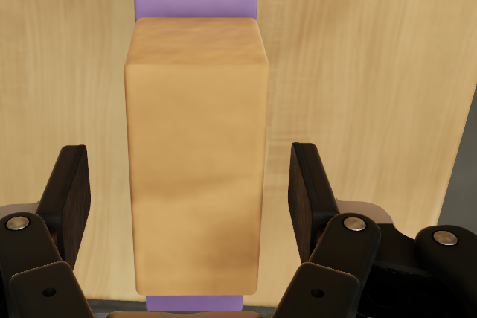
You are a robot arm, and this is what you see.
Question: What's the minimum gripper opening that fits around the small wooden arch block at pixel <210, 223> in centimeters?
Answer: 3.6

Question: How long is the small wooden arch block at pixel <210, 223> from one end to the other in centimeters?
Answer: 8.2

